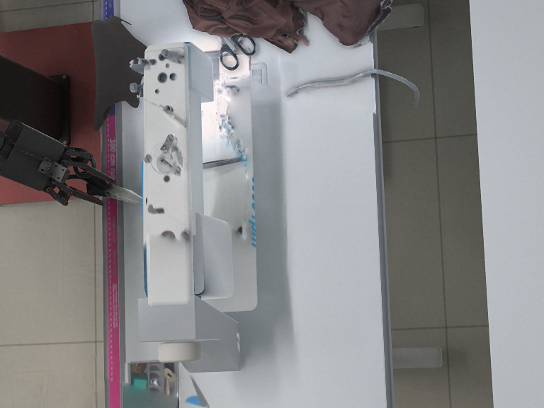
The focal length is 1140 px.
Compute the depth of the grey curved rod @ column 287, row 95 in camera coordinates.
2.07 m
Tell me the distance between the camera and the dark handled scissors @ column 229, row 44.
2.11 m
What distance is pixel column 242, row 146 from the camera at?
2.09 m
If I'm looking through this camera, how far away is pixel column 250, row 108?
2.09 m
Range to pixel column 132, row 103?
2.14 m
